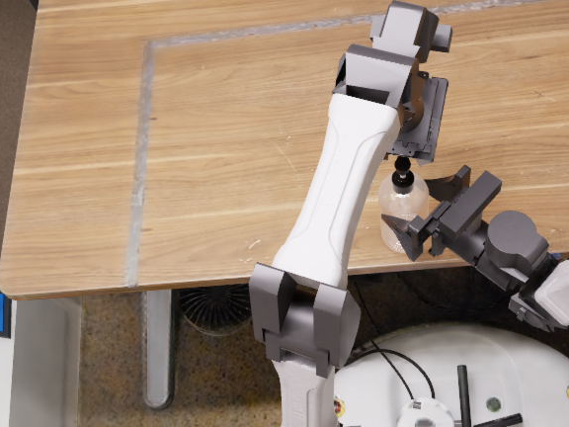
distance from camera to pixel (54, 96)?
1.47 meters
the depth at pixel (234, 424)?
2.05 meters
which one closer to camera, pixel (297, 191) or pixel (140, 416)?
pixel (297, 191)
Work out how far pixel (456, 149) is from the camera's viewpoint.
1.31 meters
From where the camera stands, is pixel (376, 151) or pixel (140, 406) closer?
pixel (376, 151)
